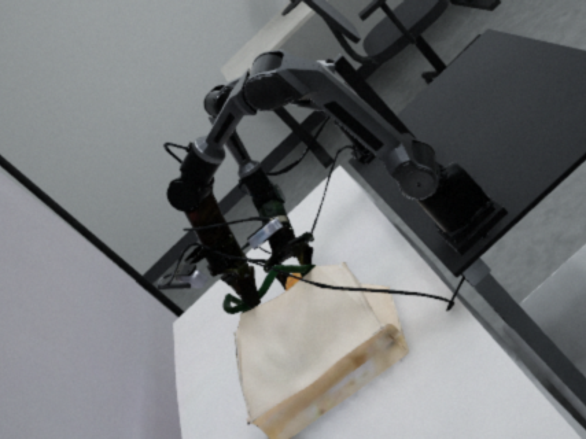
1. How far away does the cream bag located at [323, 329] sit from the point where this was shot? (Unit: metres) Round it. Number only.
1.4
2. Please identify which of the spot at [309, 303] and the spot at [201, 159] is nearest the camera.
spot at [201, 159]
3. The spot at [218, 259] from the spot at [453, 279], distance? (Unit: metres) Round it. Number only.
1.6
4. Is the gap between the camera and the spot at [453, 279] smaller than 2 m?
No.
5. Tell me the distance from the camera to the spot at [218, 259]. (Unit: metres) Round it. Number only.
1.4
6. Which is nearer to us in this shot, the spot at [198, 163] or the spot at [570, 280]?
spot at [198, 163]
